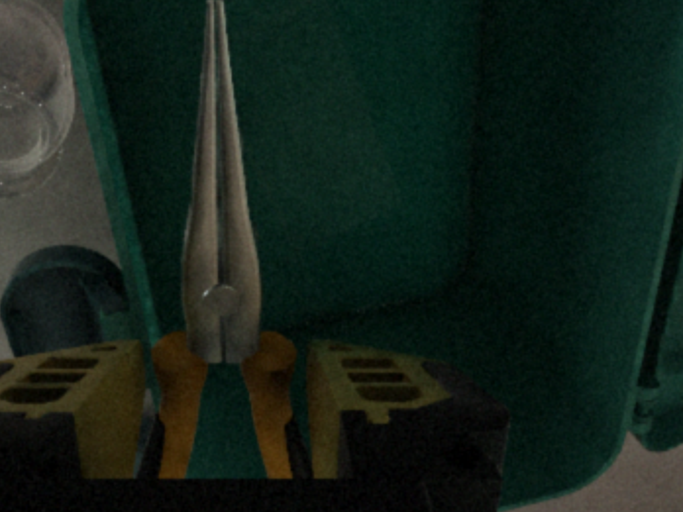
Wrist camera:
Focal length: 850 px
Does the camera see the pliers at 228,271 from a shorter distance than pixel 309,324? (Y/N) Y
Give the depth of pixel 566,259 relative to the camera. 31.1 cm
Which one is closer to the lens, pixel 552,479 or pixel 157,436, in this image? pixel 157,436
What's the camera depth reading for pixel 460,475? 11.6 cm
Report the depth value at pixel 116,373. 15.7 cm
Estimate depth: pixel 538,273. 33.4 cm
